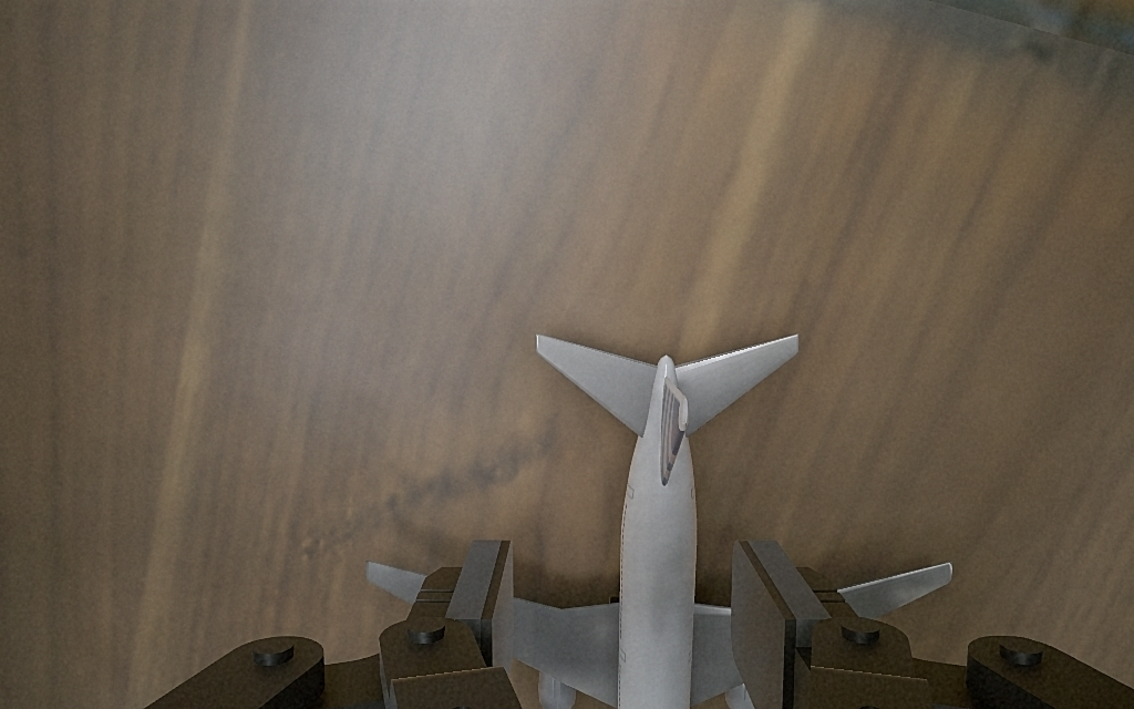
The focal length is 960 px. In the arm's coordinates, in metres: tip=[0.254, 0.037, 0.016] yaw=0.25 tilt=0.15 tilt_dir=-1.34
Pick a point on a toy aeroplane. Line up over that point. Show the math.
Toy aeroplane: at (608, 649)
Where the gripper would land: (610, 466)
Error right in the picture: about 0.000 m
Error up in the picture: about -0.040 m
Picture right, in the arm's axes = (cos(yaw), sin(yaw)) = (cos(0.25), sin(0.25)) = (0.969, 0.247)
Picture up, in the arm's axes = (-sin(yaw), cos(yaw)) = (-0.247, 0.969)
Move = error right * picture right + error up * picture up = 0.000 * (0.969, 0.247) + (-0.040) * (-0.247, 0.969) = (0.010, -0.039) m
Goal = tip + move = (0.254, 0.037) + (0.010, -0.039) = (0.264, -0.002) m
Distance to move = sqrt(0.010^2 + (-0.039)^2) = 0.040 m
Lined up to begin with (within 0.02 m)? 0.040 >= 0.02, so no
